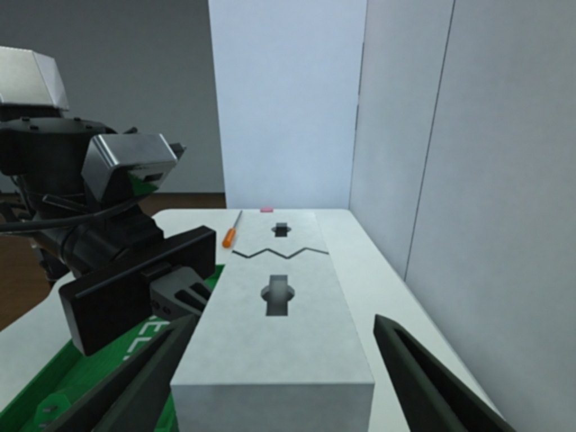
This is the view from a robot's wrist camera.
[request] How far away does the spot at pixel 463,23 sit from the point where this was shot, in cm?
[reply] 28.7 cm
[request] How far away from the viewer does the spot at pixel 165,159 sit, in cm?
[reply] 16.2 cm
[request] Give the depth of the spot at pixel 439,237 relative to the camera. In cm, please.
[reply] 33.5 cm
[request] Give the depth of the spot at pixel 123,359 relative to the camera. In cm, please.
[reply] 28.3 cm
[request] How much farther from the viewer is the spot at pixel 401,94 than the spot at pixel 406,431, in cm?
[reply] 21.7 cm
